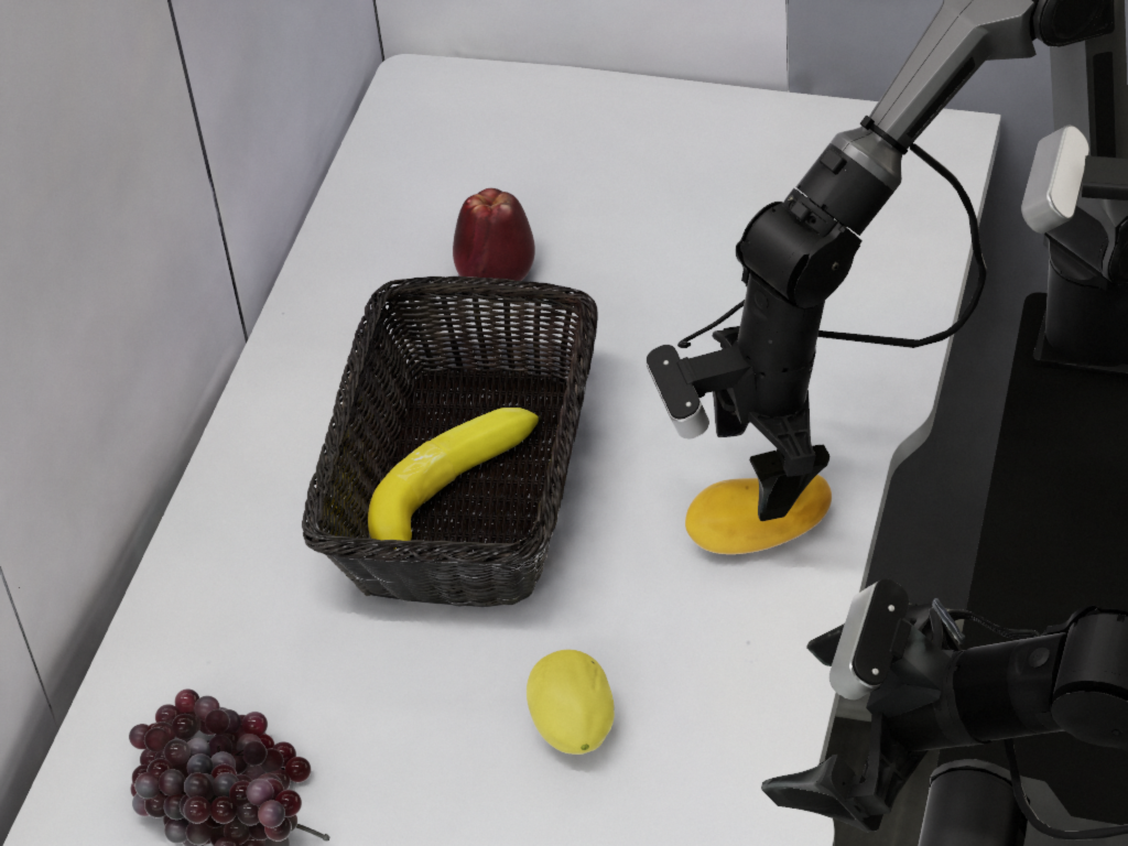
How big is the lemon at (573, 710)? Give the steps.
True span ≈ 8.0 cm
Edge pixels: (554, 652), (587, 752)
Span in pixels = √((587 - 554)² + (752 - 652)²) = 105 px
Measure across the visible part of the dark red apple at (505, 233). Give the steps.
True span ≈ 6.7 cm
Edge pixels: (455, 230), (533, 236)
Span in pixels = √((533 - 455)² + (236 - 230)²) = 78 px
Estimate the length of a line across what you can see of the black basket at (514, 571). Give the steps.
True span ≈ 19.6 cm
Edge pixels: (332, 411), (568, 463)
Span in pixels = √((568 - 332)² + (463 - 411)²) = 242 px
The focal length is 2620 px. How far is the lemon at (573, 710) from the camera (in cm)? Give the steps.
Distance = focal length · true span / span in pixels = 2620 · 8.0 / 105 = 199.6 cm
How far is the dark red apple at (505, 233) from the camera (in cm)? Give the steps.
Distance = focal length · true span / span in pixels = 2620 · 6.7 / 78 = 225.1 cm
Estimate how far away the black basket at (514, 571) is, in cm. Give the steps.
Distance = focal length · true span / span in pixels = 2620 · 19.6 / 242 = 212.2 cm
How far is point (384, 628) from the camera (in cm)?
201.8
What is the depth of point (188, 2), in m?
2.033
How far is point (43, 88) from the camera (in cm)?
182.9
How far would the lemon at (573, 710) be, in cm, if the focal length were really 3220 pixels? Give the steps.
Distance = focal length · true span / span in pixels = 3220 · 8.0 / 105 = 245.3 cm
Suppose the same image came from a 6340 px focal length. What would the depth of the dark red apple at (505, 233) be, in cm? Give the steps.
Distance = focal length · true span / span in pixels = 6340 · 6.7 / 78 = 544.6 cm
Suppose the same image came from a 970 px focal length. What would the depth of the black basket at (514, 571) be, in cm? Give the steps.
Distance = focal length · true span / span in pixels = 970 · 19.6 / 242 = 78.6 cm
